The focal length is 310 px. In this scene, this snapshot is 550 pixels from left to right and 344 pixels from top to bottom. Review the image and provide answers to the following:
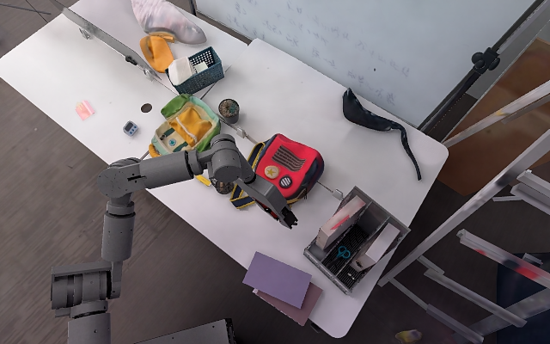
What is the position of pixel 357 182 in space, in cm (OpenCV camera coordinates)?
(37.8, 4.9, 142.3)

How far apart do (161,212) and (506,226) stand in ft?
7.565

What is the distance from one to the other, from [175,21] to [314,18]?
0.839 m

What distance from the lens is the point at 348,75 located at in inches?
62.45

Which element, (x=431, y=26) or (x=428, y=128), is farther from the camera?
(x=428, y=128)

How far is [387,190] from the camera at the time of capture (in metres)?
1.401

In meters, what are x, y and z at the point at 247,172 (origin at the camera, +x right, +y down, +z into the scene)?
(-0.077, 0.001, 0.847)

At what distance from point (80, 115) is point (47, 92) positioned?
284 mm

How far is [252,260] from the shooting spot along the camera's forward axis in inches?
49.08

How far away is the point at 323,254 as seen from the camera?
1.293 meters

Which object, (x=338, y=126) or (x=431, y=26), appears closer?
(x=431, y=26)

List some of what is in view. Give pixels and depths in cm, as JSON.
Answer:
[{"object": "black strap", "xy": [355, 111], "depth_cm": 154.9}, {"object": "purple book", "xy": [272, 279], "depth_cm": 121.3}, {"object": "pale bag", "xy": [177, 26], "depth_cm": 178.0}]

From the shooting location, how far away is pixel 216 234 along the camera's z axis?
1.358 meters

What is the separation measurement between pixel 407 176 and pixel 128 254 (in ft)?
3.883

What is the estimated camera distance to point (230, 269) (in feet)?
6.520

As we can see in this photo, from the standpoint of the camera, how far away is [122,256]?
815mm

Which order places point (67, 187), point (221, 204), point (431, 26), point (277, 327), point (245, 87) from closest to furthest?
point (431, 26)
point (221, 204)
point (245, 87)
point (277, 327)
point (67, 187)

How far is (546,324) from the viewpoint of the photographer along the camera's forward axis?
144.9 centimetres
